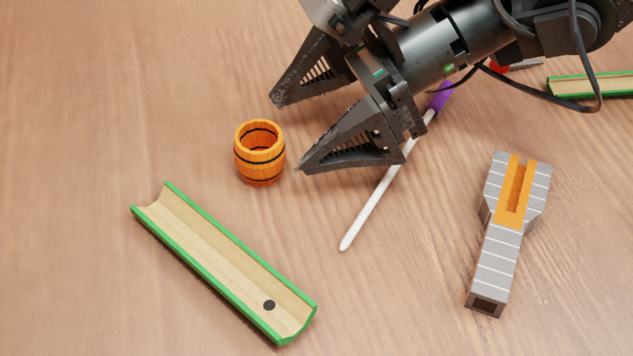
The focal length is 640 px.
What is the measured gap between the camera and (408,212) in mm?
523

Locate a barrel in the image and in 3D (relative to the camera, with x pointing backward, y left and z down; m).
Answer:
(267, 143), at (-0.546, 0.042, -0.029)

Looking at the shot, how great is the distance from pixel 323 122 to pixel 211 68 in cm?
13.3

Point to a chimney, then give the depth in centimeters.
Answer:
[504, 200], 50.1 centimeters

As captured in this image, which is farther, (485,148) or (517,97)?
(517,97)

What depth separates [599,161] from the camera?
1.834ft

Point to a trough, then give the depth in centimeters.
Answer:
[223,250], 48.4 centimeters

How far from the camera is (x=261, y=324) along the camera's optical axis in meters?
0.431

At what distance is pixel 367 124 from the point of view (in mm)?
457

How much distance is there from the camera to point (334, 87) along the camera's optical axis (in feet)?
1.834

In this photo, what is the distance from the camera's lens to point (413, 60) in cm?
48.1

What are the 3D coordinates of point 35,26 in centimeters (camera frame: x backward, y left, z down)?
(-66.9, 29.6, -16.0)

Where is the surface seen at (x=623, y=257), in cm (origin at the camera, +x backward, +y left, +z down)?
(-49.8, -24.0, 6.2)

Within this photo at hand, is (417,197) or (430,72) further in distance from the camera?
(417,197)

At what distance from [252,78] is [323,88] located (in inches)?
3.88

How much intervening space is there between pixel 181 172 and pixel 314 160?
0.433 ft

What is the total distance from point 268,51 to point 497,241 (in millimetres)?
307

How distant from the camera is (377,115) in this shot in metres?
0.450

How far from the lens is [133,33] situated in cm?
66.4

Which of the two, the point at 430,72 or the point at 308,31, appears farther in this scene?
the point at 308,31
